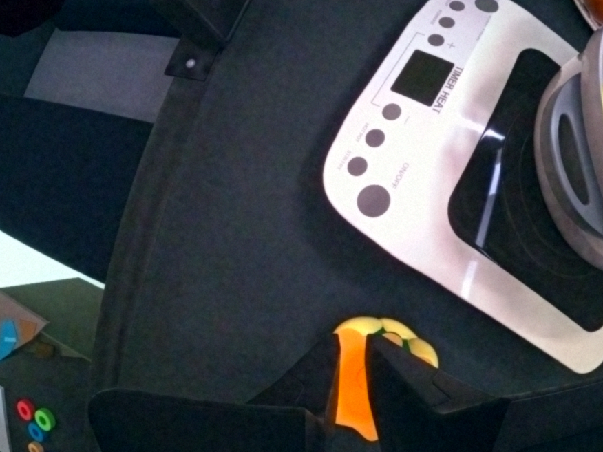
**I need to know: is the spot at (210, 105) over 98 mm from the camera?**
Yep.

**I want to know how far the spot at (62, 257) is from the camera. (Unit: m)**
0.316

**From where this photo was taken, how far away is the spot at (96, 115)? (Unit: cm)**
32.4

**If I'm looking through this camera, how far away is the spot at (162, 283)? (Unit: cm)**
17.4

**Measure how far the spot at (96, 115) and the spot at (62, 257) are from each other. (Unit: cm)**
15.6

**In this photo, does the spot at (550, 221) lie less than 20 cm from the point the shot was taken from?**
Yep.

